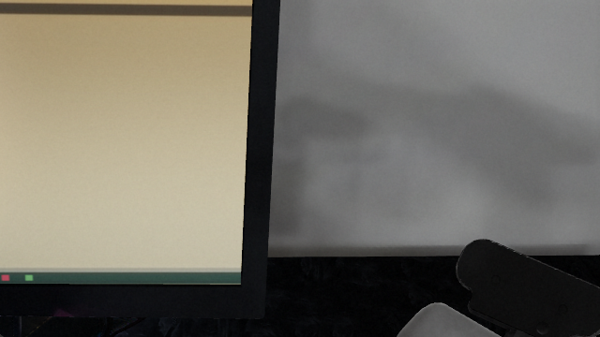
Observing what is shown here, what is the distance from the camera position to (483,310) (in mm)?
1036

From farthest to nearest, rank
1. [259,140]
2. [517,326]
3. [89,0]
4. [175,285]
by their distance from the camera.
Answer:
[175,285]
[259,140]
[89,0]
[517,326]

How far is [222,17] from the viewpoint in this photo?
3.642ft

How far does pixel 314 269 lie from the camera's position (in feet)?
4.700

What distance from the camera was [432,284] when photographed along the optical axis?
1.424 meters

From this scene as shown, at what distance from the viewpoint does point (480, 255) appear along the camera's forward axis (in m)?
1.045

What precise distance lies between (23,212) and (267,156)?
18.0 cm

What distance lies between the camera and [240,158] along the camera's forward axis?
1.179 meters

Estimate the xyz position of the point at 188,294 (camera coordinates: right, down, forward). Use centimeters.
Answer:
(-8.3, 9.4, 124.8)

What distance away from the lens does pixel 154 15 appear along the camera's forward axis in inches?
43.55

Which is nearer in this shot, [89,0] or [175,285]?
[89,0]

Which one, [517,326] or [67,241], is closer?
[517,326]

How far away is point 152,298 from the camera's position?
1248mm

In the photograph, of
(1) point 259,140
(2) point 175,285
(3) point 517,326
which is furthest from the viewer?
(2) point 175,285

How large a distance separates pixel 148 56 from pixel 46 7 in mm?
77

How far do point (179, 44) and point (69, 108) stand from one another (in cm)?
9.1

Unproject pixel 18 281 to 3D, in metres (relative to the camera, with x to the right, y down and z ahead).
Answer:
(-0.208, 0.083, 1.233)

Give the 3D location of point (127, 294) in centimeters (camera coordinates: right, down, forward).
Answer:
(-12.8, 9.4, 124.4)

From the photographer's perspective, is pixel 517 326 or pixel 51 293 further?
pixel 51 293

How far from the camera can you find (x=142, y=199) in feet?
3.923

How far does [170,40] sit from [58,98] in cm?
8.9

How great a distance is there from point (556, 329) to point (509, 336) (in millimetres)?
29

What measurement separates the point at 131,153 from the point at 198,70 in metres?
0.084
